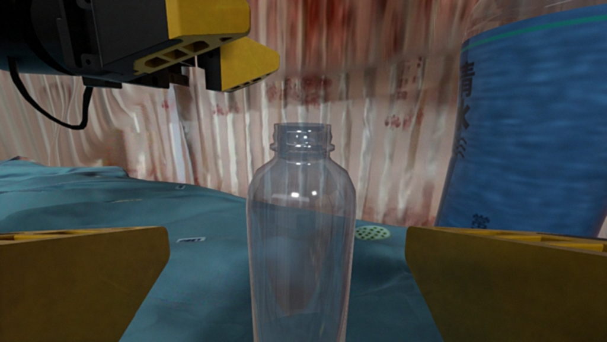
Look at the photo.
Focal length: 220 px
Q: need to line up on the surface at 42,72, how much each way
I need it in cm.
A: 19.2 cm to the left, 8.3 cm up
Q: need to line up on the surface at 86,108, how much each way
I need it in cm.
A: 16.9 cm to the left, 5.7 cm up
Q: need to line up on the surface at 539,41, how much each way
I need it in cm.
A: 11.6 cm to the right, 8.2 cm up
